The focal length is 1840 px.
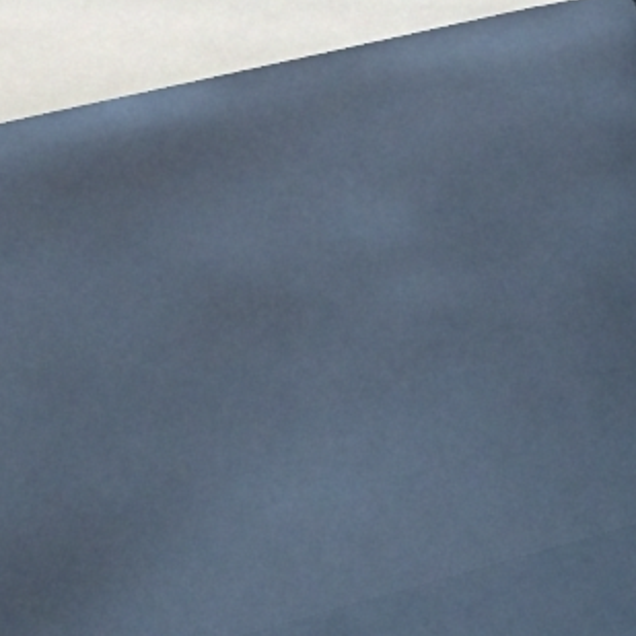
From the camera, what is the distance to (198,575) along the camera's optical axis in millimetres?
92

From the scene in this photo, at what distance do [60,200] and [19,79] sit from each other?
13 mm

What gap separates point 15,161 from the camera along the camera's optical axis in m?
0.11

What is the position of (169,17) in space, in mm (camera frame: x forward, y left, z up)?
(122, 9, 19)

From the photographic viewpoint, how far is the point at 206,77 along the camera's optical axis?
4.66 inches

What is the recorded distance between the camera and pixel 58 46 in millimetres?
120

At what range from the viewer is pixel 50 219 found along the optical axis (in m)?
0.11

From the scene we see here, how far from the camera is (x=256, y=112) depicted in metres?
0.11

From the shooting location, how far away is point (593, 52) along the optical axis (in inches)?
4.57

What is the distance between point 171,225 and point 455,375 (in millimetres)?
19

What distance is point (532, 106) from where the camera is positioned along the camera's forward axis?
0.371 feet

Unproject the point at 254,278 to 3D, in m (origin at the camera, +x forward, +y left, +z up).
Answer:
(0.105, 0.004, 0.002)

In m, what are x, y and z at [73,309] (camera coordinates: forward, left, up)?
(0.104, 0.013, 0.000)

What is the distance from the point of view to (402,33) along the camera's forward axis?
0.396 feet
